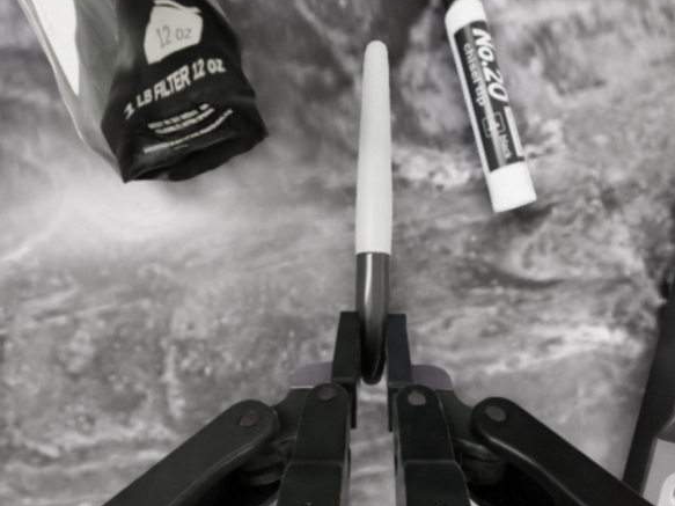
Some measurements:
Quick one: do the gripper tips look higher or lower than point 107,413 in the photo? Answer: Higher
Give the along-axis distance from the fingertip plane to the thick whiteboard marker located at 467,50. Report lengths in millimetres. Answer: Approximately 75 millimeters
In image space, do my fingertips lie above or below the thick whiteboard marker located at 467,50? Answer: Below
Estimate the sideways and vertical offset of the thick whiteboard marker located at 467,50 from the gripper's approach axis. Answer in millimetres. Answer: 41 millimeters right and 99 millimeters up
